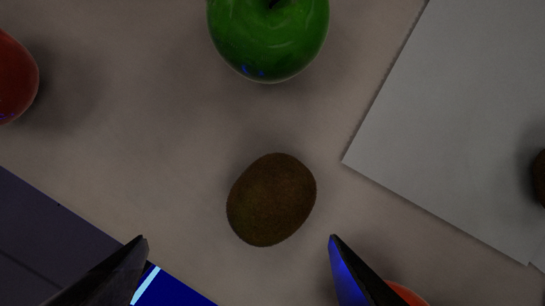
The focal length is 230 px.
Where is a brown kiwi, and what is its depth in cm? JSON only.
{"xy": [253, 202], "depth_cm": 14.7}
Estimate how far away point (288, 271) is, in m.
0.203
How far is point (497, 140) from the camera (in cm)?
20.6
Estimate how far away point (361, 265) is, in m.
0.081
